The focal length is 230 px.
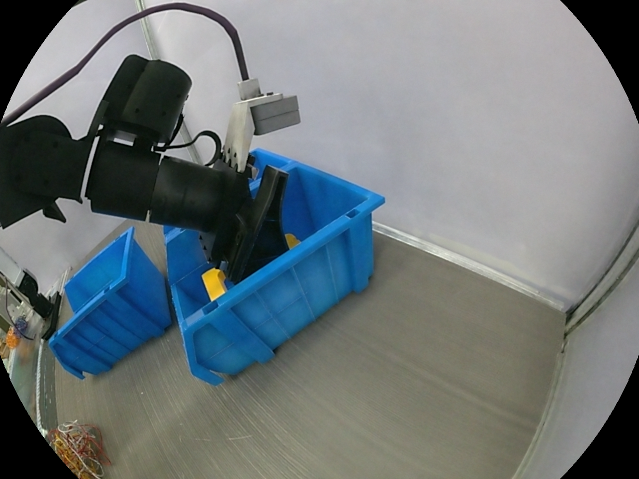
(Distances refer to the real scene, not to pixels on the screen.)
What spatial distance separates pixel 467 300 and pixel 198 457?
0.34 metres

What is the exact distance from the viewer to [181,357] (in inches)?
9.53

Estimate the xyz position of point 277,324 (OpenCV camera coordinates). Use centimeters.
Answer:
(-4.1, 8.3, 21.6)

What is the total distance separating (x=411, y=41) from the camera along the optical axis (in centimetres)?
16.9

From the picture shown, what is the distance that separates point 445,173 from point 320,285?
0.655 feet

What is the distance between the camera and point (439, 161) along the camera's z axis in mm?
246

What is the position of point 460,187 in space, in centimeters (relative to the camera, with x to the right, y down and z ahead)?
(17.3, -6.3, 24.6)

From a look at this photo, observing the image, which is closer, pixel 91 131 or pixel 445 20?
pixel 91 131

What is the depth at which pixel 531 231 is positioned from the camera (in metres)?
0.20

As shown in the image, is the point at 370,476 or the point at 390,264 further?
the point at 390,264

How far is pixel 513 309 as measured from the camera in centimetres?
19.5

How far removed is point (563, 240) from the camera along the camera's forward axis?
0.547 feet

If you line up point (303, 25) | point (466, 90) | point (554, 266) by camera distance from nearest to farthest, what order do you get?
1. point (466, 90)
2. point (554, 266)
3. point (303, 25)

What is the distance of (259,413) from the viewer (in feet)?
0.60

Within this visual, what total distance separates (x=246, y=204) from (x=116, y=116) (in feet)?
0.53

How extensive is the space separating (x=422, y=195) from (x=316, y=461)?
0.33 m

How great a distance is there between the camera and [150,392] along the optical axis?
20.3cm
